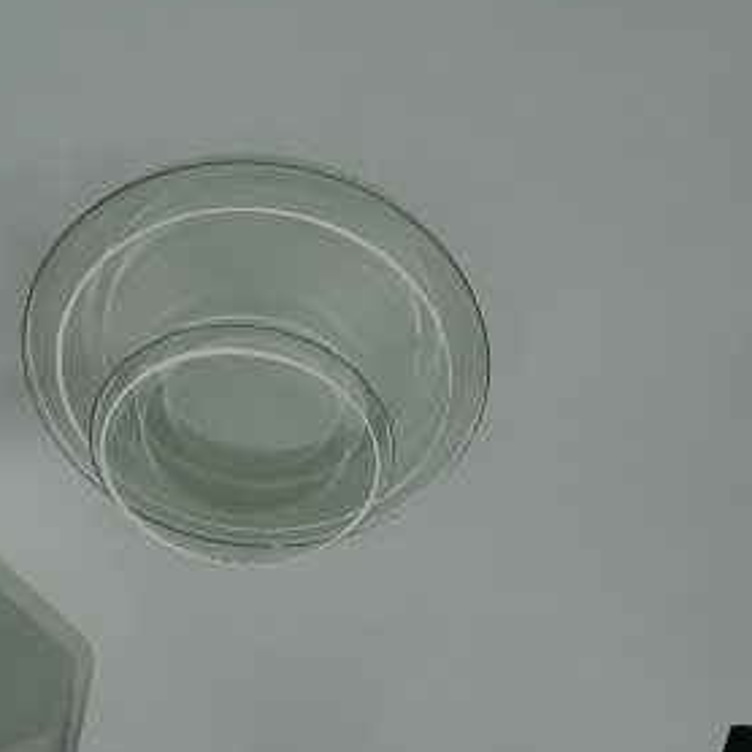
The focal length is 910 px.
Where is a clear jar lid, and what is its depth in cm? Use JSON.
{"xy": [223, 369], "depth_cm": 15.5}
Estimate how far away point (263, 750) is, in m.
0.285
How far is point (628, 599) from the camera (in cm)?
25.0
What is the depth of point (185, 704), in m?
0.274
